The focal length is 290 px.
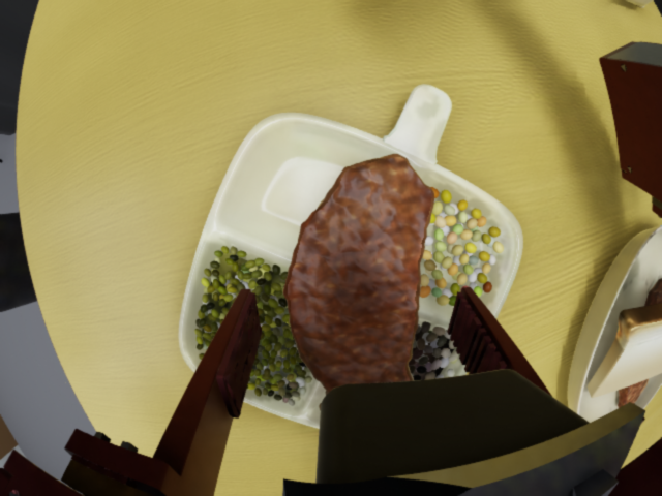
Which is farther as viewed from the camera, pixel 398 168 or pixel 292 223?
pixel 292 223

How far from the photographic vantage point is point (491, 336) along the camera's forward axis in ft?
0.274

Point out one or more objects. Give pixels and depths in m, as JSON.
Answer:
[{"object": "bread slice", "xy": [634, 340], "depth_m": 0.118}]

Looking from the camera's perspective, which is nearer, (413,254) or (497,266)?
(413,254)

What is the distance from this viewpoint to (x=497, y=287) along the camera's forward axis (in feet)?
0.483

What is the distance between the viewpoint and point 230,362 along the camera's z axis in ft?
0.249

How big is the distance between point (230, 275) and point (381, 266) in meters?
0.076

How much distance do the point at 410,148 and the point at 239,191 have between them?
0.287 ft

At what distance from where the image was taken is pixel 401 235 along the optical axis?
4.89 inches

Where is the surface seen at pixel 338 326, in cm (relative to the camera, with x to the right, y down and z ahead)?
(0.4, 3.5, 13.0)

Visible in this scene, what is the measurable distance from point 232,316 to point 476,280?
0.135 metres

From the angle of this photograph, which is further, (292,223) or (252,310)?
(292,223)

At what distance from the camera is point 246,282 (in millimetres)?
150

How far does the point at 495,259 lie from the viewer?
0.149 m

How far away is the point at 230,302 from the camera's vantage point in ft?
0.498

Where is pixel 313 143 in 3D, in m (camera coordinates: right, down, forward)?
(-0.009, -0.054, 0.144)

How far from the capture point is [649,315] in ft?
0.363

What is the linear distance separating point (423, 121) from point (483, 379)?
0.130m
